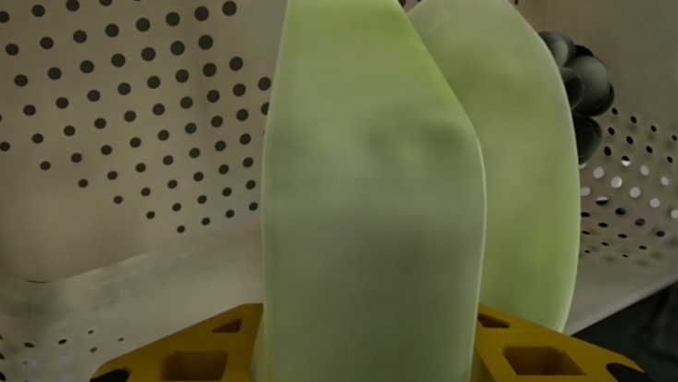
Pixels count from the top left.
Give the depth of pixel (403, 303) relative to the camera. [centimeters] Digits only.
10.3
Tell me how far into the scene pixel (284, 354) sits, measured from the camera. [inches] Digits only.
4.2
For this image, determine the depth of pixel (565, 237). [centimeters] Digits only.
15.1
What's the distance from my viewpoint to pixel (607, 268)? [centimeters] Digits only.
34.0
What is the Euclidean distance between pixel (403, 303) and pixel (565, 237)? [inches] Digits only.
2.5
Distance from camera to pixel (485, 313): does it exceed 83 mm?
yes
